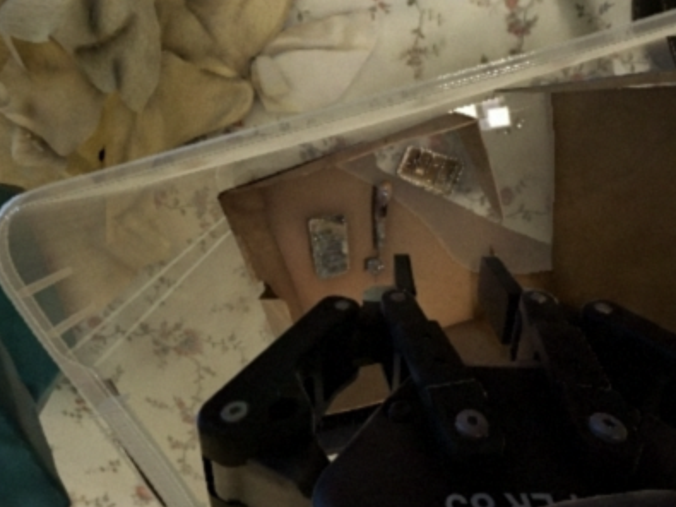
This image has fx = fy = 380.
closer to viewer the brown cardboard box seen at column 673, row 194 vs the crumpled off-white cloth seen at column 298, row 72	the brown cardboard box
length of the crumpled off-white cloth seen at column 298, row 72	0.14 m
